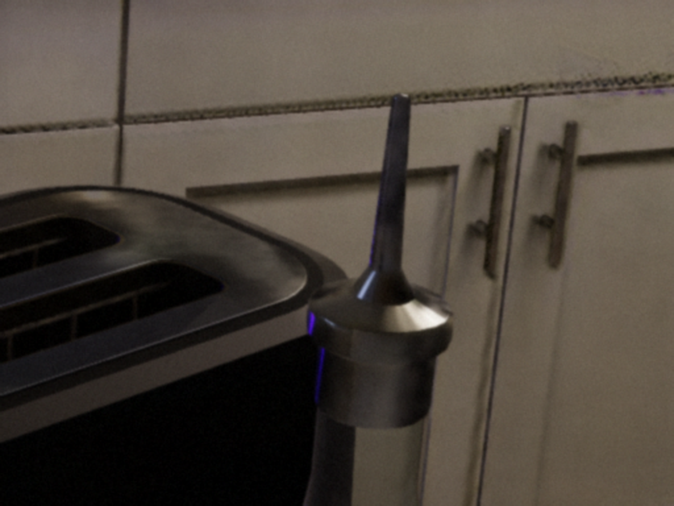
Between pixel [300, 398] and pixel [435, 457], how far is it (m)? Just the number.
1.72
Checking: how far is pixel [285, 96] from my camera right now (m)? Just the number.
2.13
From the camera's point of view, is pixel [435, 457] or pixel [300, 398] farther away?
pixel [435, 457]
Pixel [467, 276]: less than 5.5 metres from camera? Answer yes or no.
Yes.
Please tell me the depth of pixel [256, 133] as seen from the camera. I need it in m. Just the number.
2.13
So how far away from us is pixel [92, 480] in this picture (m)? Just the number.
0.60
